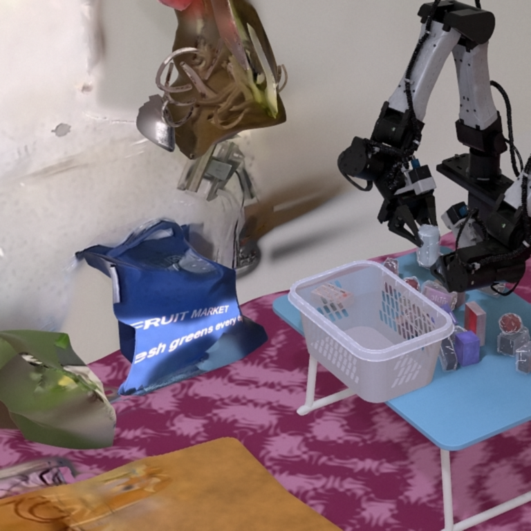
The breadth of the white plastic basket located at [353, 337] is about 0.30 m.
